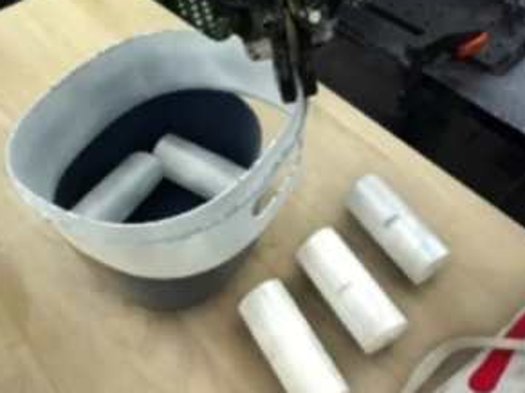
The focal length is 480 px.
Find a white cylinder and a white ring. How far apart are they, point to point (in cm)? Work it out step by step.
White cylinder: at (379, 316), depth ~ 29.2 cm
White ring: at (109, 83), depth ~ 27.6 cm
Gap across the image ~ 21.0 cm
Depth gap = 29.2 - 27.6 = 1.6 cm
Straight-line distance = sqrt(gap across the image**2 + depth gap**2) = sqrt(21.0**2 + 1.6**2) = 21.1 cm
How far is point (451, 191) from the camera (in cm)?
38.5
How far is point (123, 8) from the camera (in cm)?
53.3
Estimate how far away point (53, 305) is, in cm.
33.3
